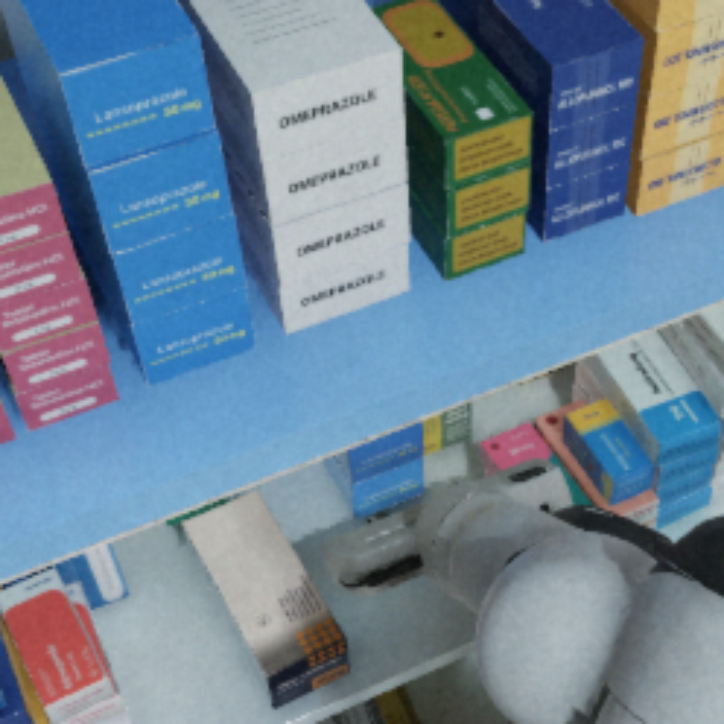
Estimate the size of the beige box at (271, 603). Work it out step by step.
Physical span ~ 19.5 cm
Opposite edges: (219, 505), (317, 688)
Span in pixels = sqrt((317 - 219)**2 + (688 - 505)**2) = 208 px
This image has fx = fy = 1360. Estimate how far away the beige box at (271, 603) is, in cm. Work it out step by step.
Depth = focal length * physical span / span in pixels = 1360 * 19.5 / 208 = 127.5 cm
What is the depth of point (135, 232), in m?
0.777
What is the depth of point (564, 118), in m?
0.873
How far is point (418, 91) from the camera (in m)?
0.872
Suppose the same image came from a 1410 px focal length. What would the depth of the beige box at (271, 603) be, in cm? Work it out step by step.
Depth = focal length * physical span / span in pixels = 1410 * 19.5 / 208 = 132.2 cm
